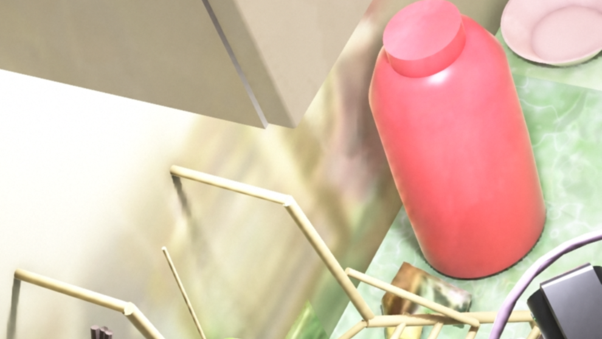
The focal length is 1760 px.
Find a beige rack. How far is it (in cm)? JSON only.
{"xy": [311, 233], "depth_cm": 135.9}
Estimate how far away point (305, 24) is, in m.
0.867
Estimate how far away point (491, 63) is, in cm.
148.1
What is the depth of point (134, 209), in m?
1.354
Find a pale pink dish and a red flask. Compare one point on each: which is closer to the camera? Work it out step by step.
Pale pink dish: at (540, 15), depth: about 181.0 cm
Red flask: at (469, 188), depth: about 153.5 cm
Compare the depths: 153.5 < 181.0
Answer: red flask
